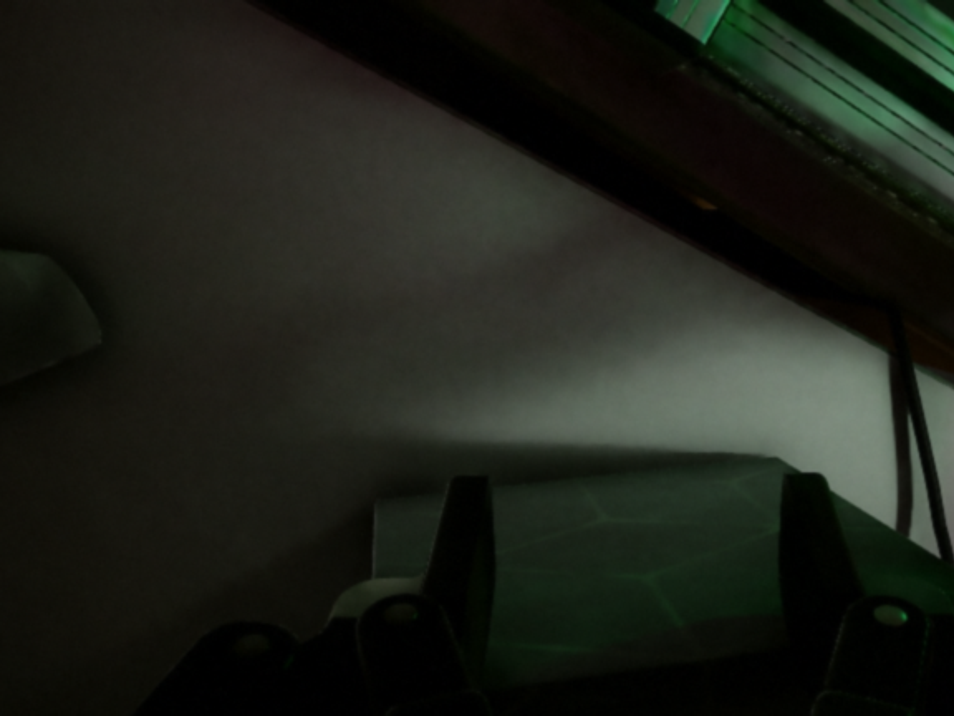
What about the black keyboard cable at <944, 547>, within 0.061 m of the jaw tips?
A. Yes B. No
B. No
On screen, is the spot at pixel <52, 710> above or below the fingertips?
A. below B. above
A. below
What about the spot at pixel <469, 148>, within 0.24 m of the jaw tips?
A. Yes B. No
A. Yes
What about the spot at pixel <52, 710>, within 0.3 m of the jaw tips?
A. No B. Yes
B. Yes
